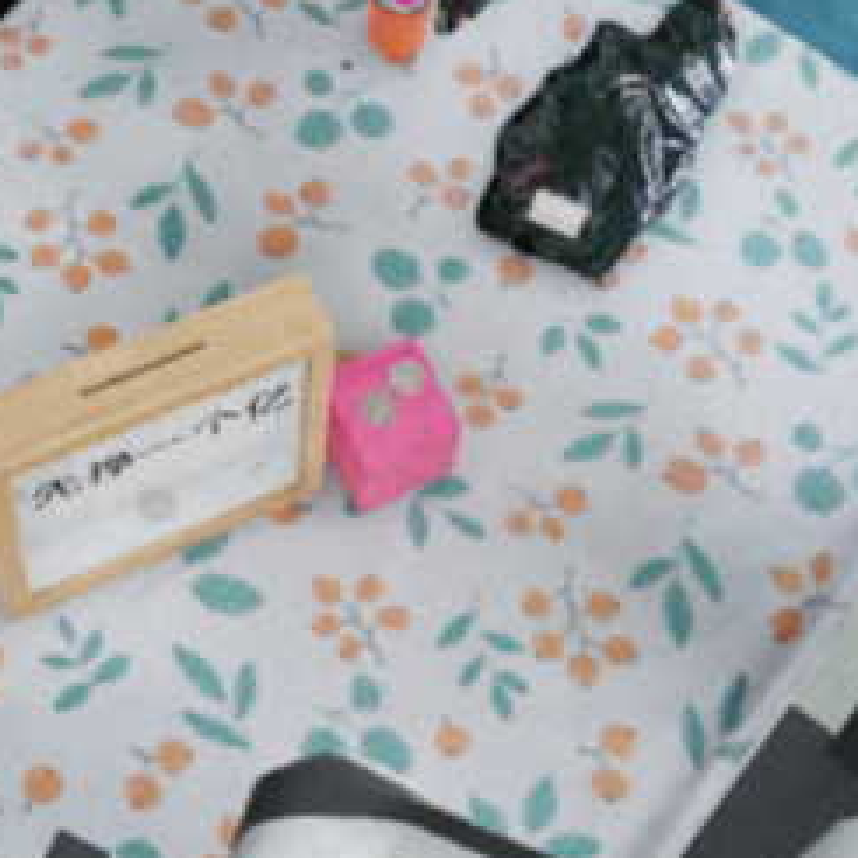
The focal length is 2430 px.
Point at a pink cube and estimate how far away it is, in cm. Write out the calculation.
Location: (429, 453)
Opposite edges: (355, 360), (418, 486)
Span in the image = sqrt((418 - 355)^2 + (486 - 360)^2) = 141 px
Physical span ≈ 9.5 cm
Distance from the camera = focal length * physical span / span in the image = 2430 * 9.5 / 141 = 163.7 cm
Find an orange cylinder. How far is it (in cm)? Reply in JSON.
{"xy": [404, 22], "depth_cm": 173.5}
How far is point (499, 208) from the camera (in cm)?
169.3
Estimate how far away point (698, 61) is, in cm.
175.7
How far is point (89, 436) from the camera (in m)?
1.374
